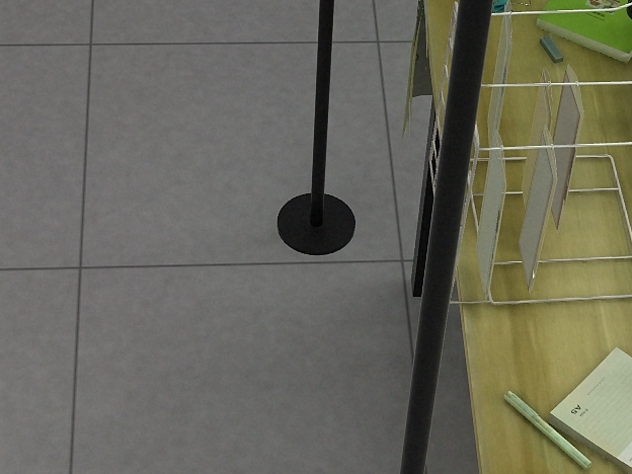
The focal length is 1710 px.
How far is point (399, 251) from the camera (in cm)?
323.8
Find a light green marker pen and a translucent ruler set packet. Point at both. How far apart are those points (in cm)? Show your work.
Light green marker pen: pixel (586, 464), depth: about 205.9 cm
Translucent ruler set packet: pixel (548, 161), depth: about 202.2 cm
Gap across the image: about 36.7 cm
Depth gap = 205.9 - 202.2 = 3.7 cm
Straight-line distance = sqrt(gap across the image^2 + depth gap^2) = sqrt(36.7^2 + 3.7^2) = 36.9 cm
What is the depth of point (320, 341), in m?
3.09
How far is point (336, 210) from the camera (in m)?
3.28
